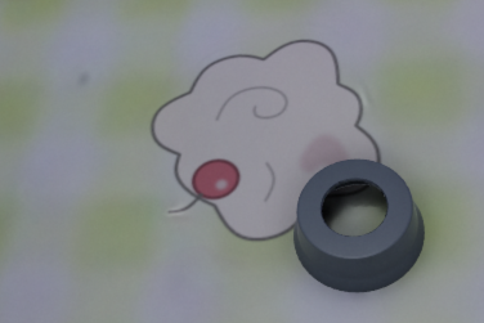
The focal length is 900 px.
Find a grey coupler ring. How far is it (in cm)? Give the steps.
Location: (348, 270)
Edge pixels: (359, 159), (359, 291)
Span in the image = 291 − 159 = 132 px
True span ≈ 3.6 cm
Depth = focal length × true span / span in the image = 900 × 3.6 / 132 = 24.5 cm
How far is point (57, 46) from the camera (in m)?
0.31
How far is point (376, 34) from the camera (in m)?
0.28
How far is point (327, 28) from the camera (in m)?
0.29
